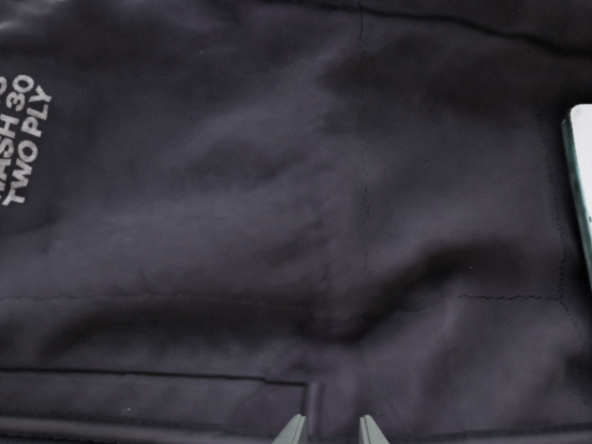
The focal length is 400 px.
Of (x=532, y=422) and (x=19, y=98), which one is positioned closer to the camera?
(x=532, y=422)

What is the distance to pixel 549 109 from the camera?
0.163 m

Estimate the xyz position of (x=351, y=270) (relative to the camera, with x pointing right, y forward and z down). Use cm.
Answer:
(1.9, 13.4, 1.7)

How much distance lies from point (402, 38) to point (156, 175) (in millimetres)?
110

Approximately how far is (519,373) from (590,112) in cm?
11.0

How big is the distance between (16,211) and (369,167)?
0.428ft

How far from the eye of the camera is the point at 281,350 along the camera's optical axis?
14.1cm

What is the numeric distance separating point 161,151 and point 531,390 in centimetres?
16.3

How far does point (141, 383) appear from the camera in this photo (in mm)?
141

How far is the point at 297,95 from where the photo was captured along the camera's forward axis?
0.153 m

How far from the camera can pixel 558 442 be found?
0.123 meters

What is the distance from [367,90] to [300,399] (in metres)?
0.117

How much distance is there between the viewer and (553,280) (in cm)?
14.7

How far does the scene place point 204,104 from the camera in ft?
0.561

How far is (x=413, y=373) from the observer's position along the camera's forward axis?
0.128m

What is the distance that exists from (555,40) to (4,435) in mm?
248

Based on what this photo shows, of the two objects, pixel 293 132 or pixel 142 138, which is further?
pixel 142 138

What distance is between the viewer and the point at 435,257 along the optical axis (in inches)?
5.55

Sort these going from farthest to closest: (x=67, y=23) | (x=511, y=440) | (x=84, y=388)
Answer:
(x=67, y=23), (x=84, y=388), (x=511, y=440)

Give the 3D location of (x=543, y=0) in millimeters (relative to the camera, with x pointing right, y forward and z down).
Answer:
(93, 141, -84)

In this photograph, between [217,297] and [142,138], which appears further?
[142,138]

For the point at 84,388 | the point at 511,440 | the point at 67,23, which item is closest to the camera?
the point at 511,440

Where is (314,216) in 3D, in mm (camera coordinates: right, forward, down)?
(7, 141, -2)
